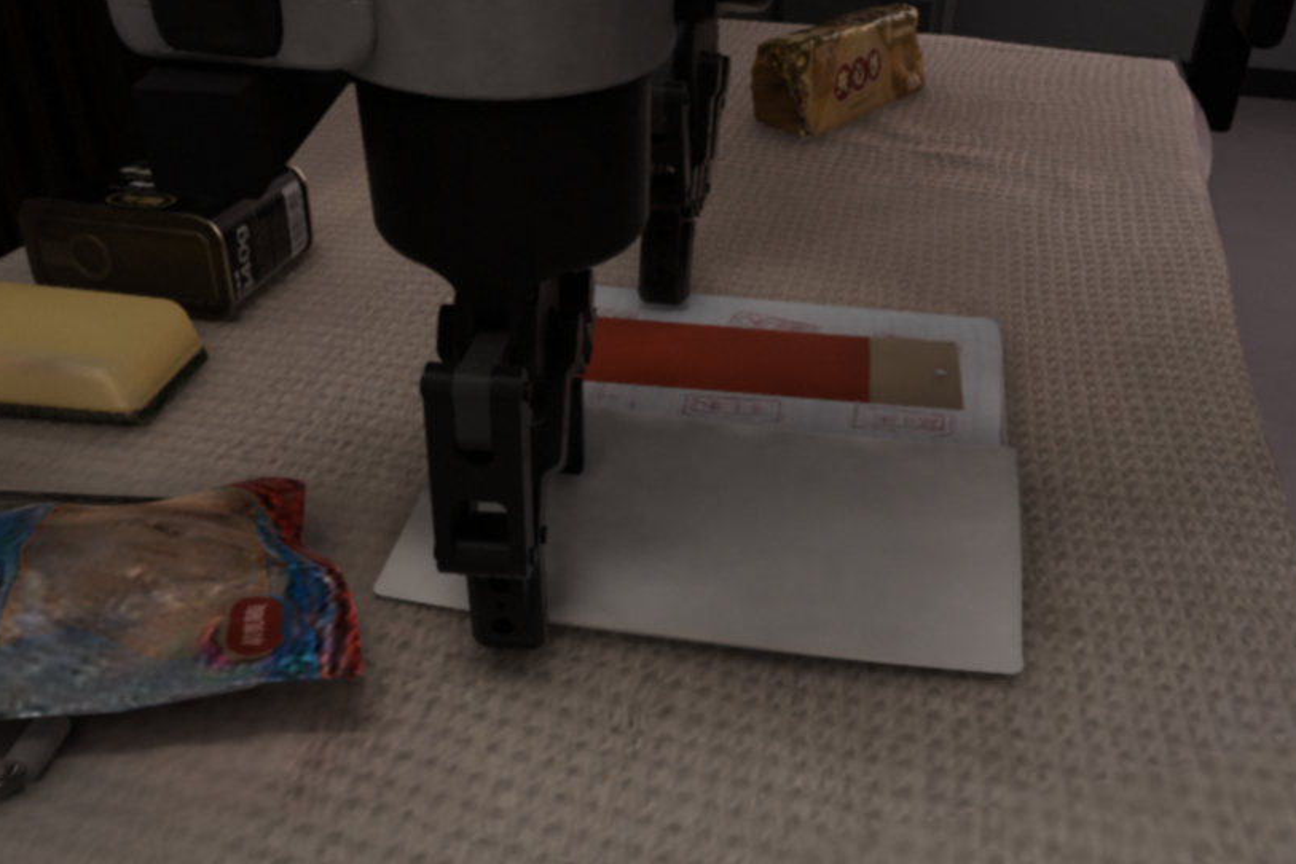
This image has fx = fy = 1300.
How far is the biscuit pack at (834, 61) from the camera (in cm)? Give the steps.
Physical span ≈ 7.0 cm
Opposite edges: (822, 24), (854, 119)
Span in pixels = sqrt((854 - 822)^2 + (119 - 24)^2) = 100 px
Distance = focal length * physical span / span in pixels = 1300 * 7.0 / 100 = 91.0 cm
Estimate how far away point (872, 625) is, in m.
0.409
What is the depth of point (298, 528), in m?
0.417
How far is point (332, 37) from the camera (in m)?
0.294
